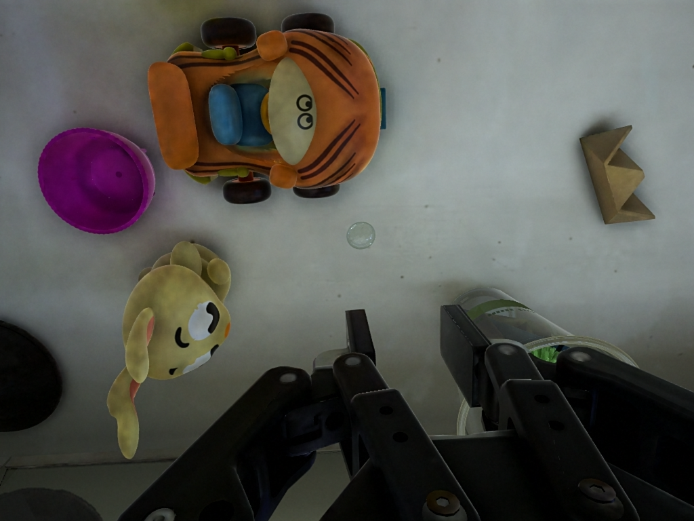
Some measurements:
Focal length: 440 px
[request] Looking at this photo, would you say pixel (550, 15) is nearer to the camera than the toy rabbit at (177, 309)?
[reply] no
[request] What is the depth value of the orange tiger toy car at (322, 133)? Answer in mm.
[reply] 218
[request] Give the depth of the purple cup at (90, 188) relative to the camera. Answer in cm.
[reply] 27.7
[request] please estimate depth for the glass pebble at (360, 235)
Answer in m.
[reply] 0.291
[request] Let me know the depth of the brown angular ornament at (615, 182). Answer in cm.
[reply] 27.2
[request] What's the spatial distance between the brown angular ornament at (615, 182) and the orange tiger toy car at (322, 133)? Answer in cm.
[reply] 18.7
